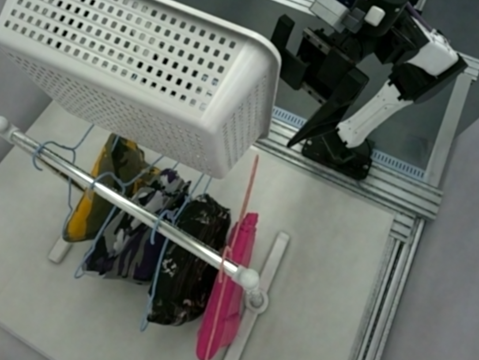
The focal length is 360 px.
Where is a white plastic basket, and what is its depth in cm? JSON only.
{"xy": [210, 121], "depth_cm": 36.4}
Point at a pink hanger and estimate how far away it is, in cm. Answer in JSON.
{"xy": [219, 279], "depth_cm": 51.7}
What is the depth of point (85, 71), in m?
0.38
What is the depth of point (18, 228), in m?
0.99
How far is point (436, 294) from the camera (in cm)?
79.8
